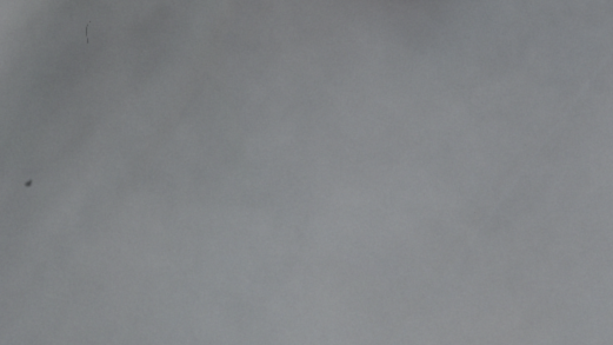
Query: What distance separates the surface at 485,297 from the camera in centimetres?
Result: Around 44.5cm
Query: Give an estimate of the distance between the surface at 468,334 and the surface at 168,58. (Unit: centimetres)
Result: Around 16.7cm
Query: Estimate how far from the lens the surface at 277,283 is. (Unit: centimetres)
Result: Around 45.4cm
